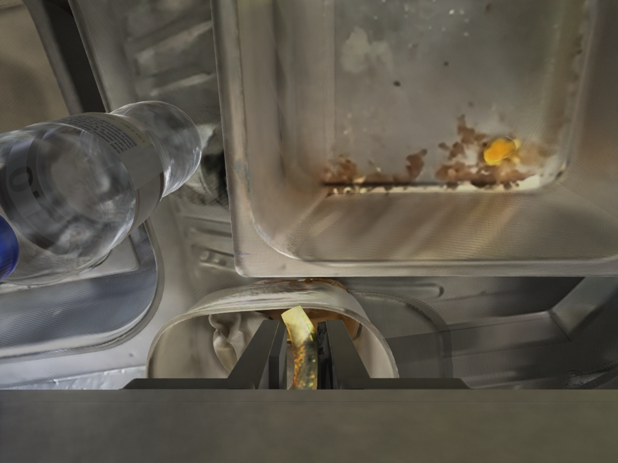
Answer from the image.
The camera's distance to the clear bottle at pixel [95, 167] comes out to 17.3 centimetres.
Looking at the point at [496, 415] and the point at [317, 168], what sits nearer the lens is the point at [496, 415].
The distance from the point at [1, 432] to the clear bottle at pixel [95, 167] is 13.1 centimetres.
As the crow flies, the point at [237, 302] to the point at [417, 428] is 24.8 centimetres.
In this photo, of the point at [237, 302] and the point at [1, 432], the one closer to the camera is the point at [1, 432].
